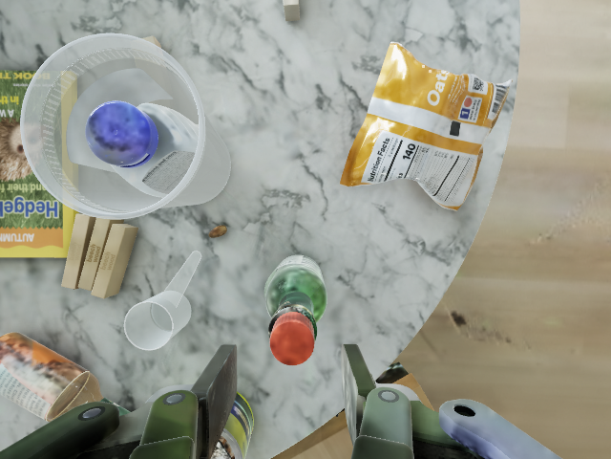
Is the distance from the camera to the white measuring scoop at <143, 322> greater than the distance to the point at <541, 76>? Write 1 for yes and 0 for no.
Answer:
0
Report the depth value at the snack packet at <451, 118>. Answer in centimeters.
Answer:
25.5 centimeters
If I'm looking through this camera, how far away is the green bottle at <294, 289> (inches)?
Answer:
8.8 inches
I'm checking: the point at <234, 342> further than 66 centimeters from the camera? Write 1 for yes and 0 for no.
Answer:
0
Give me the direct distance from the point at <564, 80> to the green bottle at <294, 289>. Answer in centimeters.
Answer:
134.3 centimeters
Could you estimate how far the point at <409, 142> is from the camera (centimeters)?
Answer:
25.8 centimeters
